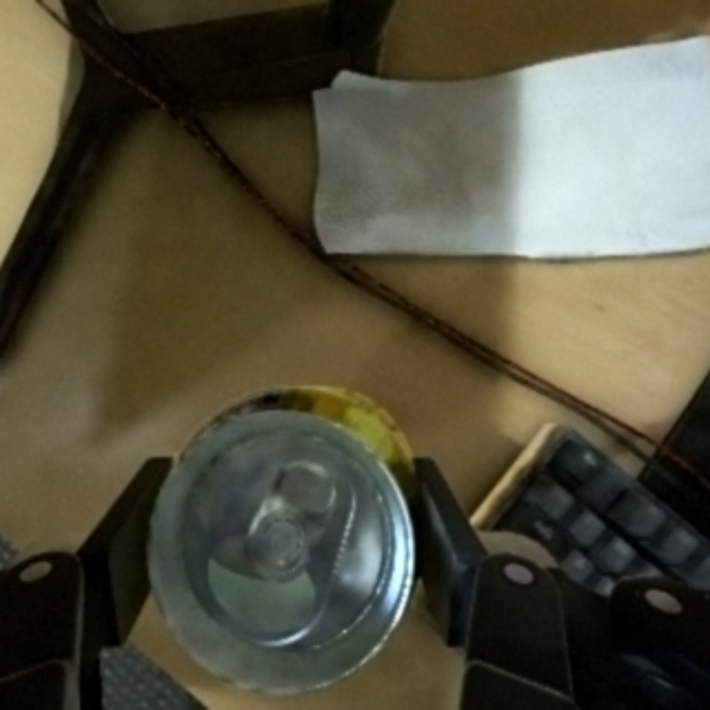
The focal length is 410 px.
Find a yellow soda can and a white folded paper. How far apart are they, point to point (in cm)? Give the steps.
Yellow soda can: pixel (251, 600), depth ≈ 13.0 cm
White folded paper: pixel (509, 156), depth ≈ 27.8 cm
Offset in the image plane ≈ 26.2 cm
Depth offset = 27.8 - 13.0 = 14.8 cm
Distance = √(offset in the image plane² + depth offset²) = √(26.2² + 14.8²) = 30.1 cm
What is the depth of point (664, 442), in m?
0.248
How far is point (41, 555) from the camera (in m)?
0.068
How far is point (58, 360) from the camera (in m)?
0.260
